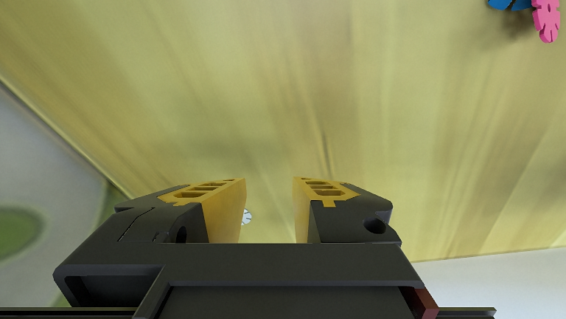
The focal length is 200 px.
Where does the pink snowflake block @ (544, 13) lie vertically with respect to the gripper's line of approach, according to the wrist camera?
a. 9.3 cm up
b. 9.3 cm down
a. 9.3 cm up
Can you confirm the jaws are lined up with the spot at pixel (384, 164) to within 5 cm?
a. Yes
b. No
b. No
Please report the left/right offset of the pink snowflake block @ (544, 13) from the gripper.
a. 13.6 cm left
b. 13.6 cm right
b. 13.6 cm right
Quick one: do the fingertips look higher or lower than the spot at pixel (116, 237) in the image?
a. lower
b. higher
b. higher
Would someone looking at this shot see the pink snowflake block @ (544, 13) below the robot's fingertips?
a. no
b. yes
a. no
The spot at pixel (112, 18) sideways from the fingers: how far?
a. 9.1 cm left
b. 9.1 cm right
a. 9.1 cm left
